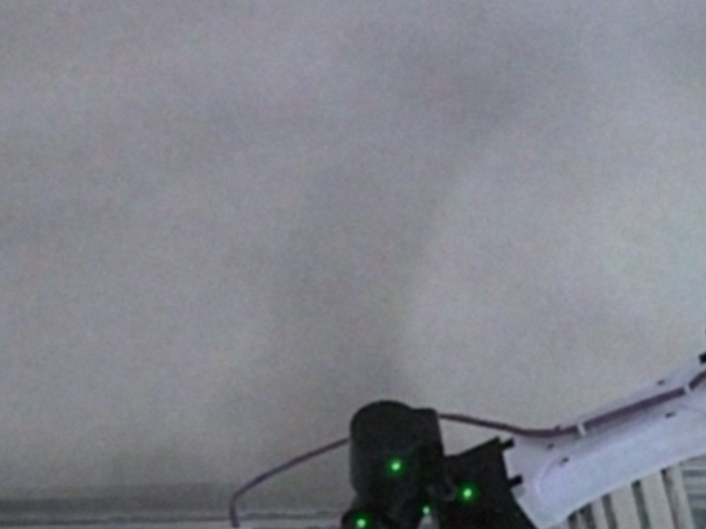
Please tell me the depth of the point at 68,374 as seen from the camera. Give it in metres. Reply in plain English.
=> The point at 68,374 has a depth from the camera of 3.06 m.
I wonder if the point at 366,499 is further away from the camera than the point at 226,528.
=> No
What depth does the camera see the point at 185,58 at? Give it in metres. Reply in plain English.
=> The depth of the point at 185,58 is 2.83 m.
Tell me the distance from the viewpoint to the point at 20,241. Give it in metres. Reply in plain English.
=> The point at 20,241 sits 2.95 m from the camera.
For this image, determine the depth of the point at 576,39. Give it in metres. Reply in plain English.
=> Seen from the camera, the point at 576,39 lies at a depth of 2.87 m.
